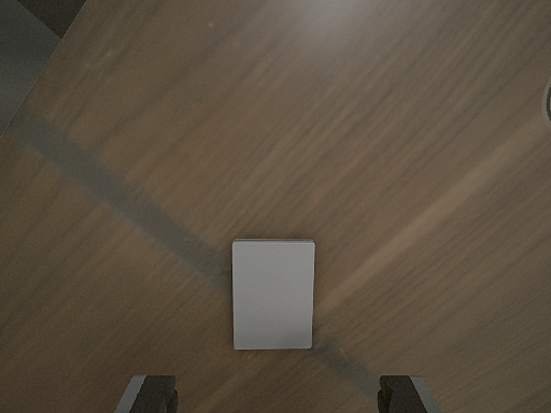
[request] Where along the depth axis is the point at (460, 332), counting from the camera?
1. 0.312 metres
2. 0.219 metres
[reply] 2
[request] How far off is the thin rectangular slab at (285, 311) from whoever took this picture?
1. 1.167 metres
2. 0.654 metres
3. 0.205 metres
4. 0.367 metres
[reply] 3
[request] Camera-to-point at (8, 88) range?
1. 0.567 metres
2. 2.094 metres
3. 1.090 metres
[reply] 1
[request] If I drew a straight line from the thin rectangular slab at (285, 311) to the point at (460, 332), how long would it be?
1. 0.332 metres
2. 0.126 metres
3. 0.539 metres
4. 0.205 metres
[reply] 2
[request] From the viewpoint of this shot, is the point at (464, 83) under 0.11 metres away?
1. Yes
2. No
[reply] 2
